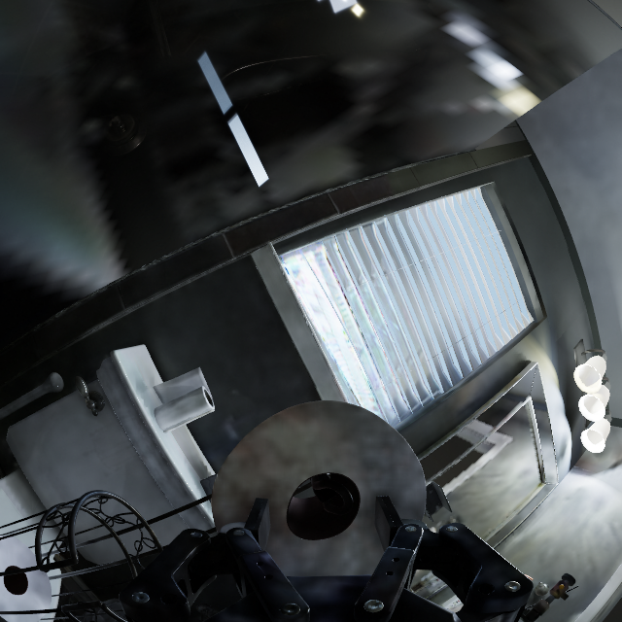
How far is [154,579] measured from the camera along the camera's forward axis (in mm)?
75

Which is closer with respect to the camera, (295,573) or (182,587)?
(182,587)

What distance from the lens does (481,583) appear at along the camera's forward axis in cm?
7.1

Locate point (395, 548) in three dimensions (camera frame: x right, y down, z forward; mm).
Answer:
(33, 93, 99)

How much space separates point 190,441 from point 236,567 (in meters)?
0.676

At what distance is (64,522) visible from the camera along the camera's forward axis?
0.182 m

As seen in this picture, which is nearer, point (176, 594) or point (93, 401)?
point (176, 594)

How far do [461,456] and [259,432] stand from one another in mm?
974

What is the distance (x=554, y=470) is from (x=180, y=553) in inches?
62.28

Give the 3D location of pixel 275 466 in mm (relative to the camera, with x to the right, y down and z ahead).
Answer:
(-21, 92, 173)

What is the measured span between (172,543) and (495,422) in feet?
3.670

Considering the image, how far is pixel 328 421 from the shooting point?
185 mm

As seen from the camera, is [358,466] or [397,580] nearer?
[397,580]

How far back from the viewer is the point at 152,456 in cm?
52.4

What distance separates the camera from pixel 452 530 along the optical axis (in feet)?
0.361

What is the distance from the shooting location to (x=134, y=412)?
520 mm

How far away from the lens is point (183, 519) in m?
0.541
